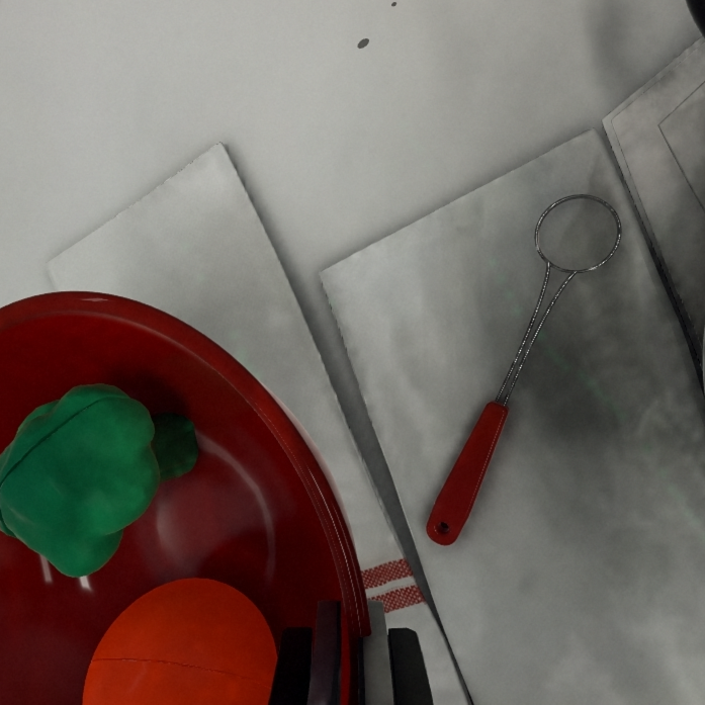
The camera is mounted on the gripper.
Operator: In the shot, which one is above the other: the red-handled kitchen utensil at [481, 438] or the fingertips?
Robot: the red-handled kitchen utensil at [481, 438]
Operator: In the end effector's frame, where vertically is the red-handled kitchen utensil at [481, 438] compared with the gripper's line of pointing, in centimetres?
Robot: up 1.1
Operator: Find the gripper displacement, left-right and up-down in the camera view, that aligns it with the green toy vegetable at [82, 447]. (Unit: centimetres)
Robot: left 7.0, up 4.0
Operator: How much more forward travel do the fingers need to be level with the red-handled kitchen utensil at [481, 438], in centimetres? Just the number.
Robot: 13.3
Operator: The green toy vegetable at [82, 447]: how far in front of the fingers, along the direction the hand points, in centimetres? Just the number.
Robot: 1.7
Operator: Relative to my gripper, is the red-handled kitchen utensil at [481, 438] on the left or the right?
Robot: right
